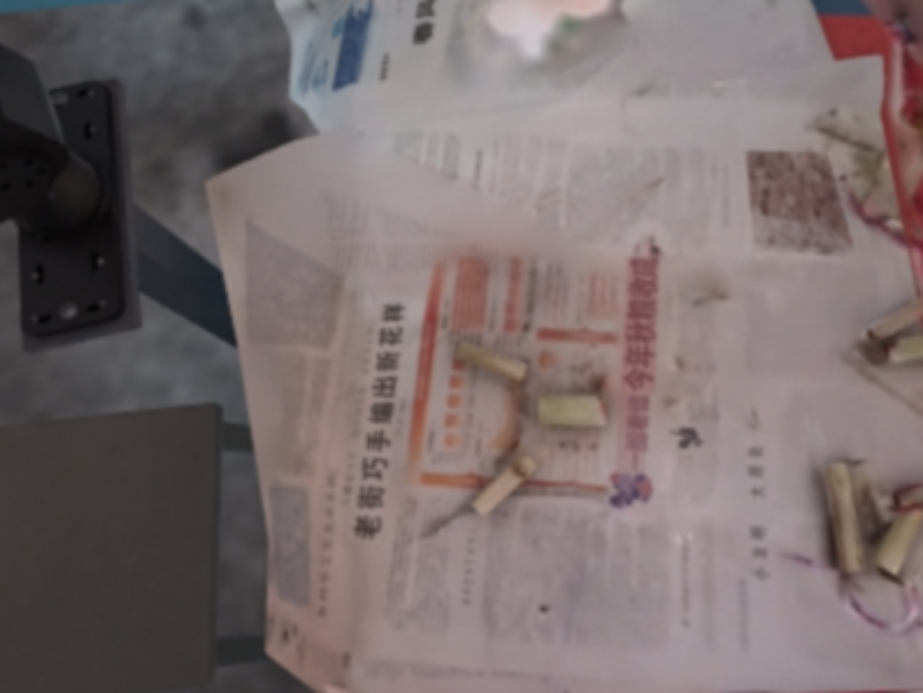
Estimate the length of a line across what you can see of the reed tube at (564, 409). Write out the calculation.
Actual span ≈ 4.3 cm
Endpoints: (539, 408), (604, 411)
Apparent span = sqrt((604 - 539)^2 + (411 - 408)^2) = 65 px
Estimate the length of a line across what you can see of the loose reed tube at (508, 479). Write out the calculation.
Actual span ≈ 4.7 cm
Endpoints: (476, 509), (530, 460)
Apparent span = sqrt((530 - 476)^2 + (509 - 460)^2) = 73 px
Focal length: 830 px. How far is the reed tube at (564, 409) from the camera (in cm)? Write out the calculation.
Depth = focal length * actual span / apparent span = 830 * 4.3 / 65 = 54.9 cm
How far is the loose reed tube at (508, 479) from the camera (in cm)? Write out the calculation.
Depth = focal length * actual span / apparent span = 830 * 4.7 / 73 = 53.4 cm
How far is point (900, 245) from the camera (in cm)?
60.8
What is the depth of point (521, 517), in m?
0.55
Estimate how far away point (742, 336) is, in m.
0.59
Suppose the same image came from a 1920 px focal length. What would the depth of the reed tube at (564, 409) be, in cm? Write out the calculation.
Depth = focal length * actual span / apparent span = 1920 * 4.3 / 65 = 127.0 cm
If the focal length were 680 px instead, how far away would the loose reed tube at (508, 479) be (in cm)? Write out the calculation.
Depth = focal length * actual span / apparent span = 680 * 4.7 / 73 = 43.8 cm
